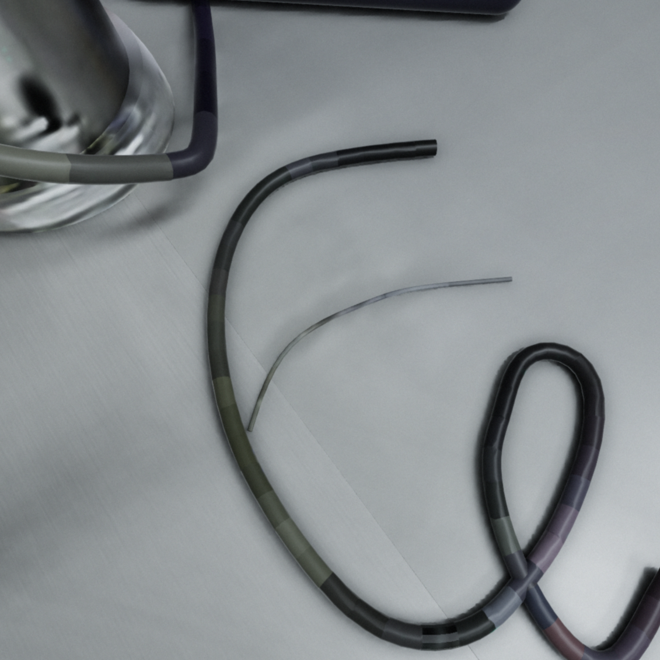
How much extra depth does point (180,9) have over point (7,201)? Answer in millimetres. 96 mm
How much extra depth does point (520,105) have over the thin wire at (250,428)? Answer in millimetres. 81 mm
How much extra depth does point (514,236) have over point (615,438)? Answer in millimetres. 45 mm
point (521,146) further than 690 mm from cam no
